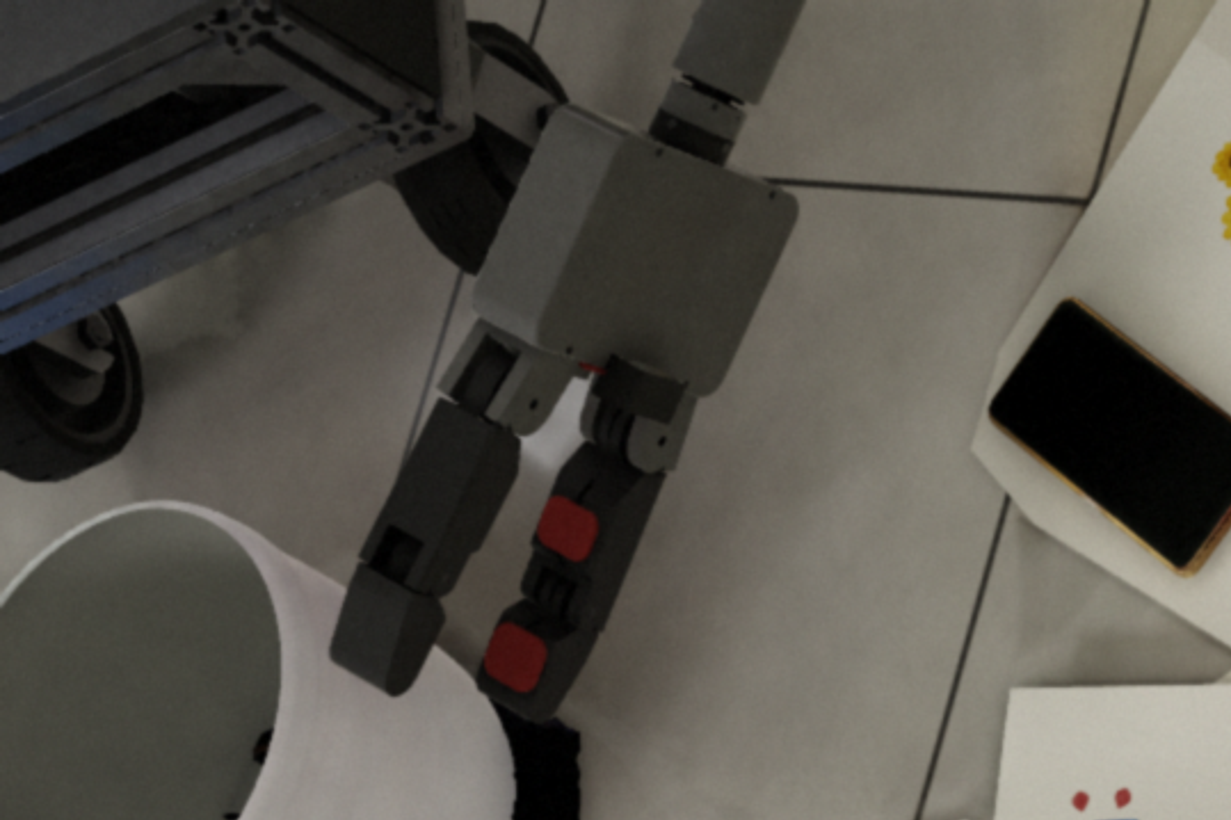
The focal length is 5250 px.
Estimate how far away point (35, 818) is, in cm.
278.4
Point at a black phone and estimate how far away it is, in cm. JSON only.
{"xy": [1115, 460], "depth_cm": 261.7}
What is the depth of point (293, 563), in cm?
268.4
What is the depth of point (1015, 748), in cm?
260.0
